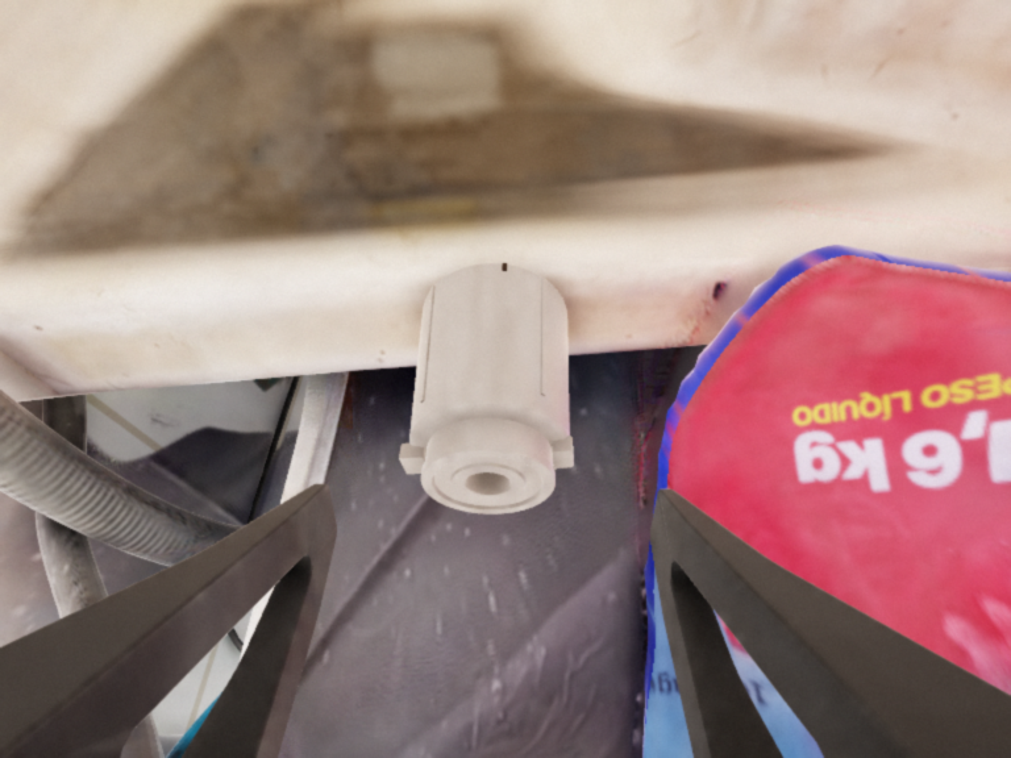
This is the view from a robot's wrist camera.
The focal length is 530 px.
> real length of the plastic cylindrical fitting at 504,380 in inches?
3
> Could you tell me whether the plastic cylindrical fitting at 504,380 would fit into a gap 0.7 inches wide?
nope
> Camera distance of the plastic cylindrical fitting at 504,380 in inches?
5
